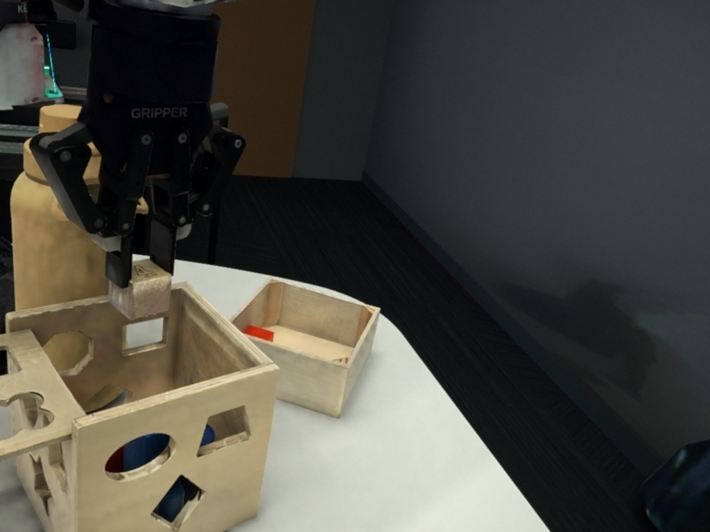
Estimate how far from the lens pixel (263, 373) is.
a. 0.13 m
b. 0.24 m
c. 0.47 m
c
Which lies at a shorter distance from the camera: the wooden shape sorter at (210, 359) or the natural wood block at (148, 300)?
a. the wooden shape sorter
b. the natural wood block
b
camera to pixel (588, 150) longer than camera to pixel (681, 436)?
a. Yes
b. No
a
